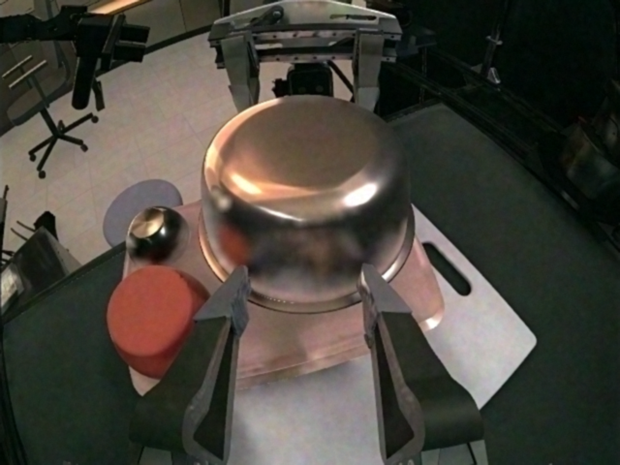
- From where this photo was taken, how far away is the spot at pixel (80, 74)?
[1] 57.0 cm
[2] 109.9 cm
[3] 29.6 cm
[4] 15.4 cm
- [3]
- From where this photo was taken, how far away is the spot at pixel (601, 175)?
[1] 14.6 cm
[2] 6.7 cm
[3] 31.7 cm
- [3]
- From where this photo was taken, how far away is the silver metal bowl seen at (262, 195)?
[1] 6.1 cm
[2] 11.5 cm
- [2]
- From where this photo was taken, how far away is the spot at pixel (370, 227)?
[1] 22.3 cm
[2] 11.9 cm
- [2]
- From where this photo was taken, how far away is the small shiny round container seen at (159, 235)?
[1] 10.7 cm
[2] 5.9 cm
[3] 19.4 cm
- [3]
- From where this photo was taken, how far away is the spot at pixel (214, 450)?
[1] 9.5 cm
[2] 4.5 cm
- [1]
